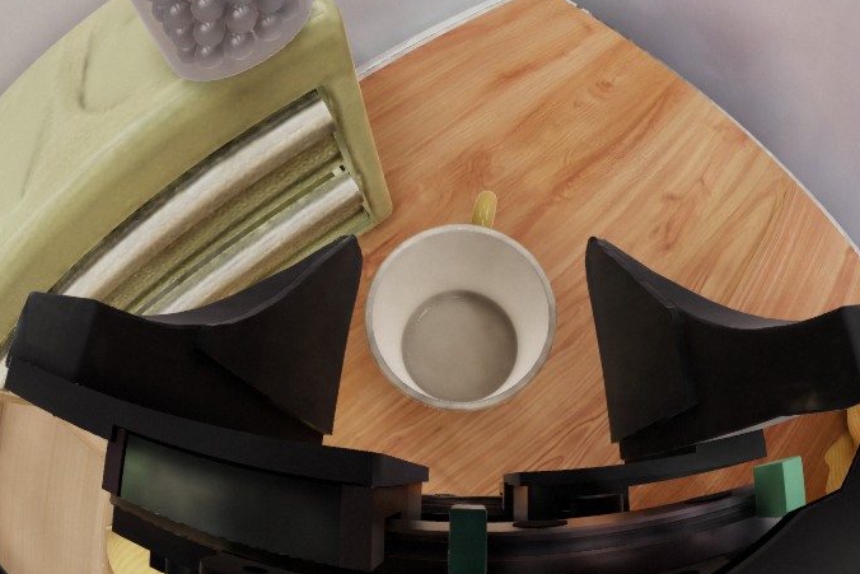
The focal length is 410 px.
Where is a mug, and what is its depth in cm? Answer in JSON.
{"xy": [430, 344], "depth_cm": 24.4}
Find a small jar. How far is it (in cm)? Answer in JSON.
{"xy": [196, 10], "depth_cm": 8.4}
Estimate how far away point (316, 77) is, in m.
0.15
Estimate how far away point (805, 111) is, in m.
0.31
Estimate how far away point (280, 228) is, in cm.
20.6
